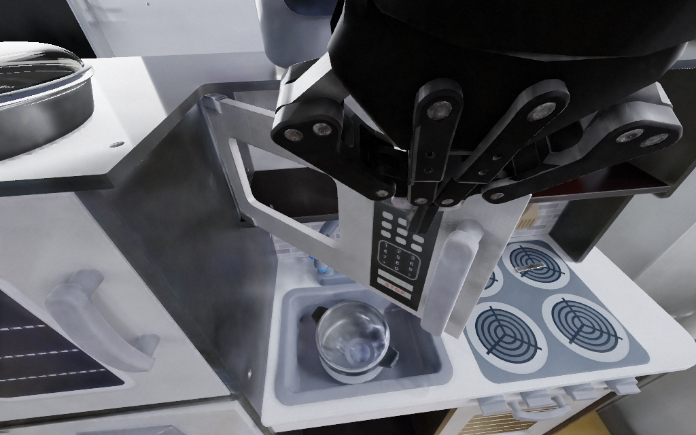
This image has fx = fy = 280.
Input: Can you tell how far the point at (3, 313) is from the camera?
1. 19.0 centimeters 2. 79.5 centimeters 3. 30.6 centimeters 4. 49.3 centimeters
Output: 1
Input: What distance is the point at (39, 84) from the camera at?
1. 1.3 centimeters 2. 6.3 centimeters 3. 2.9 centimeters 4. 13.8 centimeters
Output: 4
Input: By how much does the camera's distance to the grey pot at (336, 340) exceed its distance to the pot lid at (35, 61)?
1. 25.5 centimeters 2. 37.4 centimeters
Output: 2
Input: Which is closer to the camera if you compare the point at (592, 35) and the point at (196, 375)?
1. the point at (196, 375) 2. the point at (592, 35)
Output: 2
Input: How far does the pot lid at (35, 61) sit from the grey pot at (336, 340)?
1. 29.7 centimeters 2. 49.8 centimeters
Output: 2
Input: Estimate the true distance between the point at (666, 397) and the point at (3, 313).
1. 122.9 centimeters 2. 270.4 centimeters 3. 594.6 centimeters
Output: 1
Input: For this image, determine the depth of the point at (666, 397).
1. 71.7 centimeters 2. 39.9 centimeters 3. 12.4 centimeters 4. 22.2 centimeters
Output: 1
